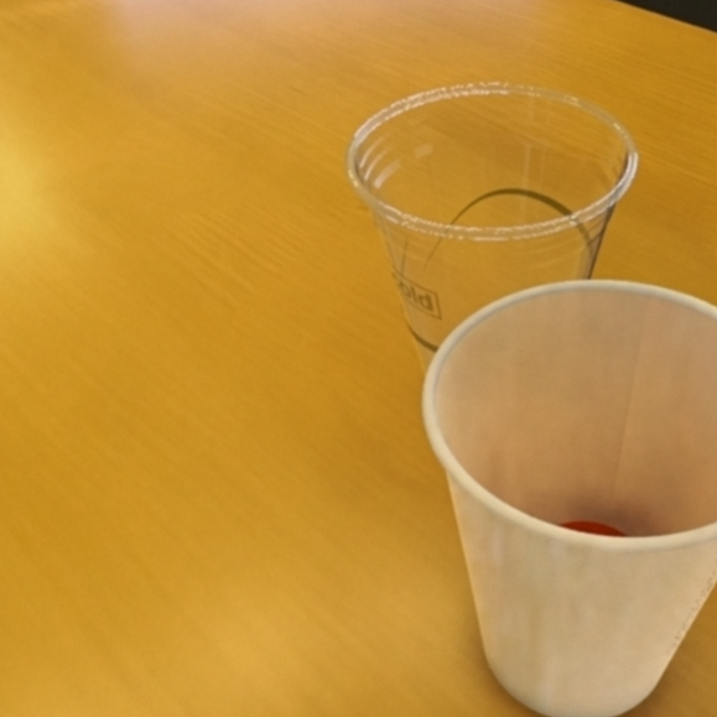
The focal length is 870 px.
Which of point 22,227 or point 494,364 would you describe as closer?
point 494,364

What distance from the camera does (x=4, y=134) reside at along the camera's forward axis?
56.8 cm

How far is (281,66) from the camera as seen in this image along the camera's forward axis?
61.3 cm

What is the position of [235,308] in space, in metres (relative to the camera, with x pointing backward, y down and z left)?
(-0.417, -0.022, 0.056)

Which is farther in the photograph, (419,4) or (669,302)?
(419,4)

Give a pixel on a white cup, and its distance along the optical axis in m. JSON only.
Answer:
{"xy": [651, 401], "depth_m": 0.242}

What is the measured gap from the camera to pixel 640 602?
0.188 metres

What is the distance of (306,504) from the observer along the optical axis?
0.323 metres

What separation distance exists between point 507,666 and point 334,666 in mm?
59

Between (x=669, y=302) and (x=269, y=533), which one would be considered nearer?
(x=669, y=302)

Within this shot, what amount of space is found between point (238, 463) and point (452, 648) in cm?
11.6

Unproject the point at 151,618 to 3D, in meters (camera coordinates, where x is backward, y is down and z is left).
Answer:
(-0.293, 0.087, 0.069)

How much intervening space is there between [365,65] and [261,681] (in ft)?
1.471

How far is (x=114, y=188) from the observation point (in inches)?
20.02

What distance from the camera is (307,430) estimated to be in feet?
1.155

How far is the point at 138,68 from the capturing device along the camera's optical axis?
62.6 centimetres

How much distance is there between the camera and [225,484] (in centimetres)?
33.5

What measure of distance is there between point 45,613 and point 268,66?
42.4 centimetres
